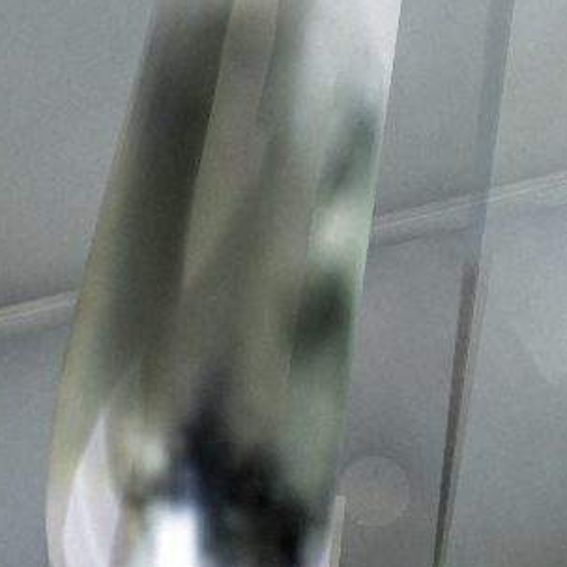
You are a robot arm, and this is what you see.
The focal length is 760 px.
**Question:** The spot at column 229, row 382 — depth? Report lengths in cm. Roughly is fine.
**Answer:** The depth is 5 cm.

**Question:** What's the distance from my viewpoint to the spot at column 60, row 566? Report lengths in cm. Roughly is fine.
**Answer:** Maybe 5 cm.

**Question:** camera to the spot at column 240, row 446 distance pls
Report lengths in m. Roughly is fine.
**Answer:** 0.05 m, roughly.

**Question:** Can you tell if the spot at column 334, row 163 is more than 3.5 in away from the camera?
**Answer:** no

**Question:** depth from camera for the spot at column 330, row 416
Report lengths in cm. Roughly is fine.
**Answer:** 5 cm from the camera.

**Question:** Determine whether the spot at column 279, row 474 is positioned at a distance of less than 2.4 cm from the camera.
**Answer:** no

